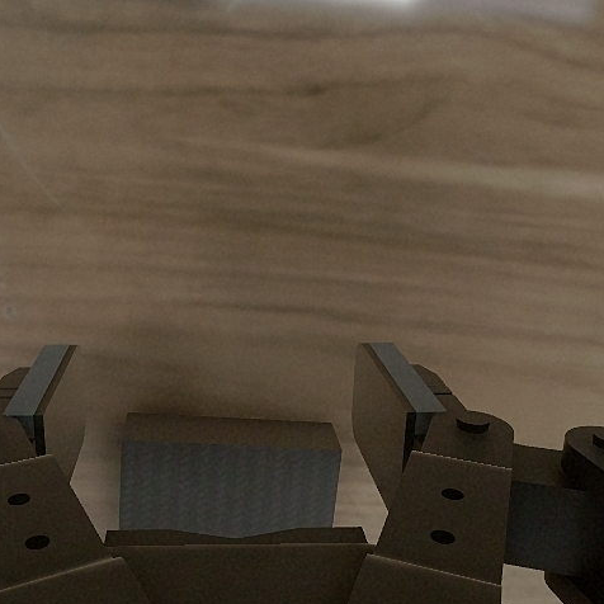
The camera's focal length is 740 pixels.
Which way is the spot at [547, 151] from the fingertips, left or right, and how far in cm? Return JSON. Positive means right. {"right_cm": 10.0}
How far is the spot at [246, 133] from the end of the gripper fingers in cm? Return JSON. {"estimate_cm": 9.2}
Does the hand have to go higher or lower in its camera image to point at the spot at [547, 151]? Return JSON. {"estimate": "up"}
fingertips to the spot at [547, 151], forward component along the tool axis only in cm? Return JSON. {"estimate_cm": 7.8}
